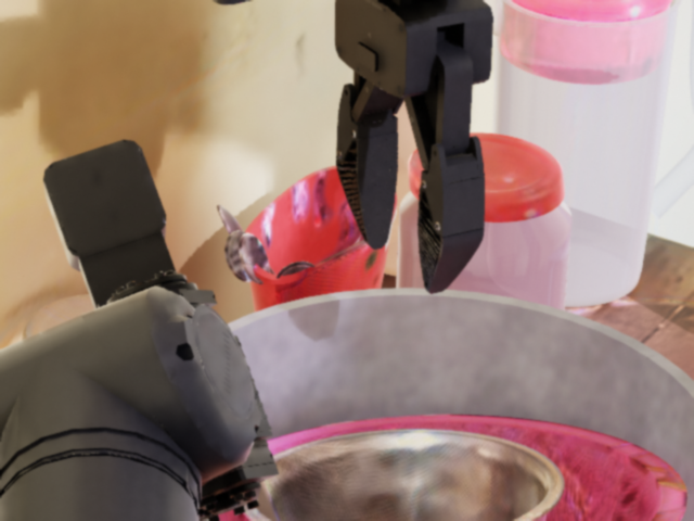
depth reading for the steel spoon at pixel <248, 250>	1.48 m
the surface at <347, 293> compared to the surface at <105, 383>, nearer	the surface at <105, 383>
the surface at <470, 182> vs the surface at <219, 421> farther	the surface at <470, 182>
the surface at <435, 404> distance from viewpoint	1.41 m
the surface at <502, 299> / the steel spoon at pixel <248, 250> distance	0.18 m
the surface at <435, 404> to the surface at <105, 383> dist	0.57 m
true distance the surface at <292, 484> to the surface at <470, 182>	0.21 m
